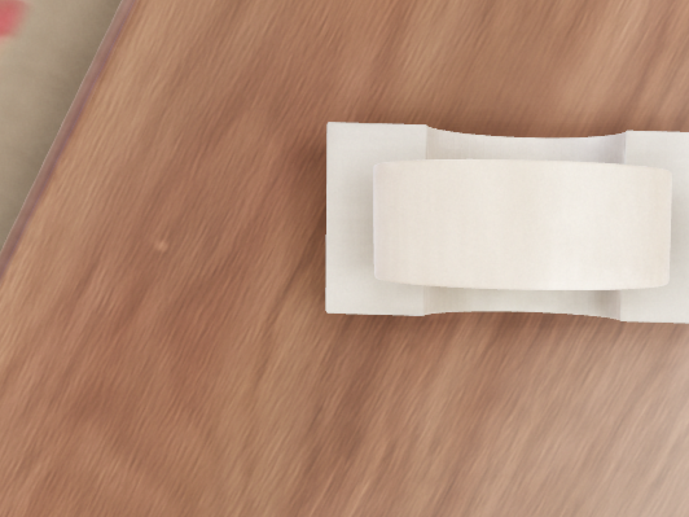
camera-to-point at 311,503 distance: 18.2cm
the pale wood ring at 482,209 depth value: 11.1cm
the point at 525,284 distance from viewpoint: 11.0cm
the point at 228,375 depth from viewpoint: 18.5cm
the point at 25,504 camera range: 19.4cm
